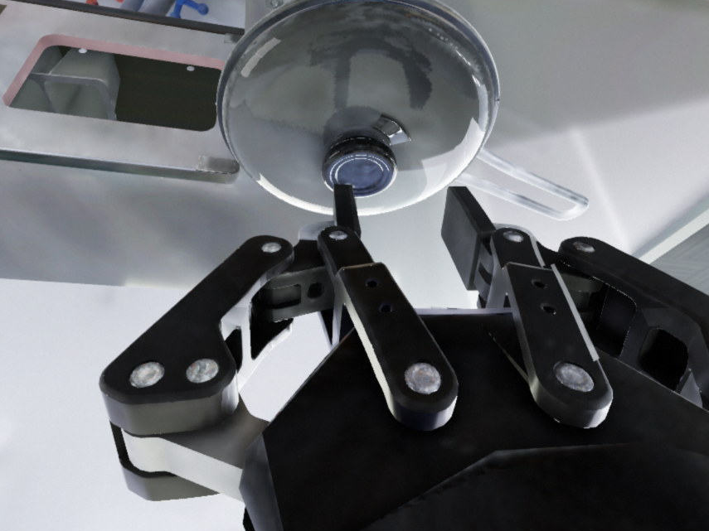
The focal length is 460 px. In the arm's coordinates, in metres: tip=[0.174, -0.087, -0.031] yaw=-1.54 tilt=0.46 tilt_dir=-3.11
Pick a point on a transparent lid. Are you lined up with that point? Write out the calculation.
Transparent lid: pixel (407, 73)
Going straight down, the gripper lands at: (391, 170)
Error right in the picture ≈ 0.003 m
Error up in the picture ≈ 0.035 m
Picture right, in the arm's axes = (cos(yaw), sin(yaw)) = (cos(-1.54), sin(-1.54)) = (0.031, -1.000)
Picture up, in the arm's axes = (-sin(yaw), cos(yaw)) = (1.000, 0.031)
Move = error right · picture right + error up · picture up = 0.003 · (0.031, -1.000) + 0.035 · (1.000, 0.031) = (0.035, -0.002) m
Goal = tip + move = (0.174, -0.087) + (0.035, -0.002) = (0.209, -0.089) m
Distance to move = √(0.035² + (-0.002)²) = 0.035 m
Lined up (within 0.02 m)? 0.035 ≥ 0.02, so no
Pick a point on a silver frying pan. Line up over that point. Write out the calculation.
Silver frying pan: pixel (569, 213)
Going straight down, the gripper lands at: (391, 170)
Error right in the picture ≈ 0.116 m
Error up in the picture ≈ -0.070 m
Picture right, in the arm's axes = (cos(yaw), sin(yaw)) = (cos(-1.54), sin(-1.54)) = (0.031, -1.000)
Picture up, in the arm's axes = (-sin(yaw), cos(yaw)) = (1.000, 0.031)
Move = error right · picture right + error up · picture up = 0.116 · (0.031, -1.000) + (-0.070) · (1.000, 0.031) = (-0.066, -0.118) m
Goal = tip + move = (0.174, -0.087) + (-0.066, -0.118) = (0.108, -0.205) m
Distance to move = √((-0.066)² + (-0.118)²) = 0.135 m
Lined up already (within 0.02 m)? 0.135 ≥ 0.02, so no
